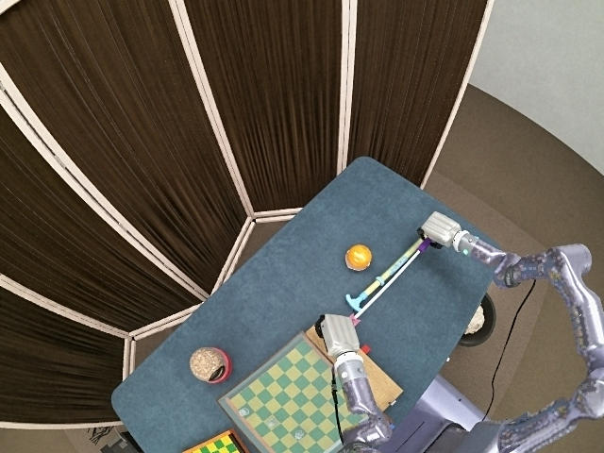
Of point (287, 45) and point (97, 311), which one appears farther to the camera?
point (97, 311)

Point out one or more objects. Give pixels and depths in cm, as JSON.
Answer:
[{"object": "long thin stick", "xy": [422, 247], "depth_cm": 83.7}, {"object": "water gun", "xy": [355, 306], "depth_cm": 82.4}, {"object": "orange ball", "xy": [361, 260], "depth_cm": 85.8}, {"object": "jar", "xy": [206, 365], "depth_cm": 67.9}]

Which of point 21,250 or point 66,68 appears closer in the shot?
point 66,68

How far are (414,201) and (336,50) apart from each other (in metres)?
0.630

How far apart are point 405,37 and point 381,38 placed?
0.096 m

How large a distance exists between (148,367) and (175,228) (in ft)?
1.794

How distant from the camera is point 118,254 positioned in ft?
2.892

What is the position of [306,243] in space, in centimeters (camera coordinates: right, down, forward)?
(1.4, 5.6, 96.6)

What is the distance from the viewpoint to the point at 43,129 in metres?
0.435

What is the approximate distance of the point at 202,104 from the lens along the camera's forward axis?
3.324ft

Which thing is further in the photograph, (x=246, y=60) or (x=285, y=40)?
(x=246, y=60)

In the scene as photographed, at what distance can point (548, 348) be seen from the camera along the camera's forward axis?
1257mm

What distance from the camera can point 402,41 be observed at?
87.3 cm

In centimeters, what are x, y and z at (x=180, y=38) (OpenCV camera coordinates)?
(-40.7, -63.3, 75.8)

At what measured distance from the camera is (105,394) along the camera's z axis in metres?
1.084

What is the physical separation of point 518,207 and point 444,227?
167.2 centimetres

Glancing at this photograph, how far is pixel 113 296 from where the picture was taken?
105.5 cm

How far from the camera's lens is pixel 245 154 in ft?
4.343
